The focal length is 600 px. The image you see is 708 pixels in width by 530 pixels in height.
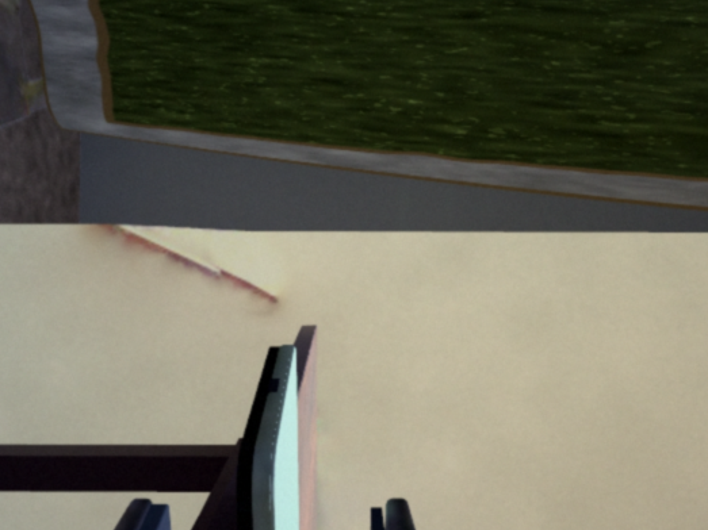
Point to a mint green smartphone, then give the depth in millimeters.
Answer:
[268,504], 128 millimeters

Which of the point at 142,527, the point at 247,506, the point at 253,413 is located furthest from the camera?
the point at 253,413

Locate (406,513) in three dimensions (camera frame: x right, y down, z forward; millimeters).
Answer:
(9, 43, 104)

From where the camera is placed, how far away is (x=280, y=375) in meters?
0.170

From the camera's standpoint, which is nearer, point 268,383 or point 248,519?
point 248,519

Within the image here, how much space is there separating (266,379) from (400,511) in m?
0.073

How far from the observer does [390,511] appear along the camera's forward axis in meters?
0.104

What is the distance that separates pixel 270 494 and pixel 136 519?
3.3 cm

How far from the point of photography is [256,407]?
15.1cm

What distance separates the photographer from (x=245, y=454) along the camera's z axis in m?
0.131

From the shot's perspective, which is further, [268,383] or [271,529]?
[268,383]

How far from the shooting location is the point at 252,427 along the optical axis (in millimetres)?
141

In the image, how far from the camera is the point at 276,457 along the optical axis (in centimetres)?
13.4

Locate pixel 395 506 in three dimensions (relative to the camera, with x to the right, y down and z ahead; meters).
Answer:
(0.007, 0.043, 0.105)

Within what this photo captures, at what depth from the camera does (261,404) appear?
153 mm

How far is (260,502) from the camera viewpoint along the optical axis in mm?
127
